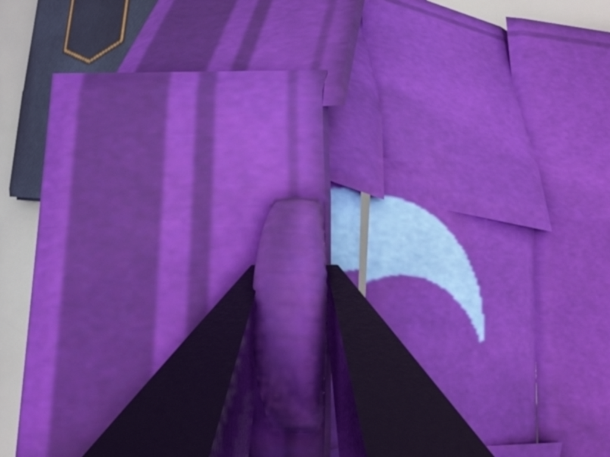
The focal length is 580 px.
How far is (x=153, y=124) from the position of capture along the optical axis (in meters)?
0.128

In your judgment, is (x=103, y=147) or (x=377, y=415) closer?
(x=377, y=415)

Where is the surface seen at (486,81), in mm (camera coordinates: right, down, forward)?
(67, -54, 215)

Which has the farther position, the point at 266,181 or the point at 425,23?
the point at 425,23

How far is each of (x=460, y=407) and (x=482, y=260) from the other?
4.7cm

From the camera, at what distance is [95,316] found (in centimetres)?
12.0

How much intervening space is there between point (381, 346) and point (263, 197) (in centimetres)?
4.7

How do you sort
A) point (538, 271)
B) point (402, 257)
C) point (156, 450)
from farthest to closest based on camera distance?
point (538, 271), point (402, 257), point (156, 450)

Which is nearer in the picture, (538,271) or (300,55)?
(300,55)

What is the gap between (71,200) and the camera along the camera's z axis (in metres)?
0.125

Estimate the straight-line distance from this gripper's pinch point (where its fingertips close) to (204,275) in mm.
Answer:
19

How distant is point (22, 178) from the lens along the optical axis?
0.443 m

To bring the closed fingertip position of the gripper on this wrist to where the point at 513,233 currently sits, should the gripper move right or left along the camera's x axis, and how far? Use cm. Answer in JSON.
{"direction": "right", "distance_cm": 7.2}

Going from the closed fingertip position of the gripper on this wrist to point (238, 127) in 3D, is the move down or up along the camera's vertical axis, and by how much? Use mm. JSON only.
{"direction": "up", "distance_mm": 33}

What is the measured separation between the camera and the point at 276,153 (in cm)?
12.4

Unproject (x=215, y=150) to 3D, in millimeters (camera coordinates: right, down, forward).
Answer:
(-19, -17, 125)

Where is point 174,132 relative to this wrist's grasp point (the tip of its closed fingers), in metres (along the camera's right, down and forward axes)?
(-0.027, -0.031, 0.009)

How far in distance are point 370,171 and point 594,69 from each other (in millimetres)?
122

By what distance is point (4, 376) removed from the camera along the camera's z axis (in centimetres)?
45.2

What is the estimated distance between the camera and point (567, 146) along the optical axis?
0.709ft

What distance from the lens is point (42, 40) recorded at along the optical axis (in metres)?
0.452

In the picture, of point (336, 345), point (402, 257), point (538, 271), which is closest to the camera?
point (336, 345)

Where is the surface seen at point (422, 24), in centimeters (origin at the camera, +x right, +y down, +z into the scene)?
(4.3, -7.5, 21.4)

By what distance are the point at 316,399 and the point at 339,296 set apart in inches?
0.76

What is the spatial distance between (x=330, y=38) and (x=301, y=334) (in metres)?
0.076

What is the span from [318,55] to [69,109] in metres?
0.058

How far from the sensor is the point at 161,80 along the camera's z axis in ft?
0.430
